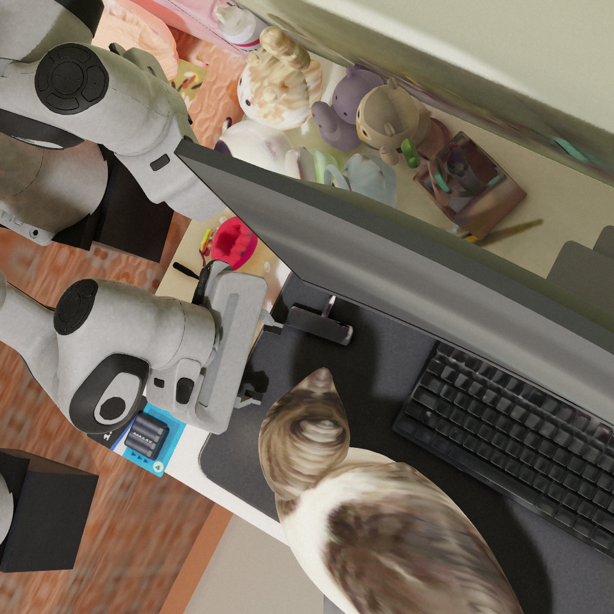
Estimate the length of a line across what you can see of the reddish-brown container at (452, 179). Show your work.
Real span ≈ 8.2 cm
Opposite edges: (431, 200), (483, 150)
Span in pixels = √((483 − 431)² + (200 − 150)²) = 72 px
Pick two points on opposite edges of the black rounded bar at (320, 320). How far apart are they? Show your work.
Real span ≈ 4.8 cm
Opposite edges: (316, 335), (329, 298)
Span in pixels = √((329 − 316)² + (335 − 298)²) = 39 px
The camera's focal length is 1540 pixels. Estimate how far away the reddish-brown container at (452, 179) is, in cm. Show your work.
Distance from the camera = focal length × real span / span in pixels = 1540 × 8.2 / 72 = 175.4 cm
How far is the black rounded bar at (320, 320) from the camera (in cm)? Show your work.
Distance from the camera = focal length × real span / span in pixels = 1540 × 4.8 / 39 = 189.5 cm
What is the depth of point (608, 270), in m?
1.473
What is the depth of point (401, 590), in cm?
170.4
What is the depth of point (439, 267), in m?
1.348
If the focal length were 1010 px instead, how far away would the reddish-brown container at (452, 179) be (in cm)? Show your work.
Distance from the camera = focal length × real span / span in pixels = 1010 × 8.2 / 72 = 115.0 cm
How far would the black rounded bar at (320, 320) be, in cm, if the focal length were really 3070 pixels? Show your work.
Distance from the camera = focal length × real span / span in pixels = 3070 × 4.8 / 39 = 377.8 cm
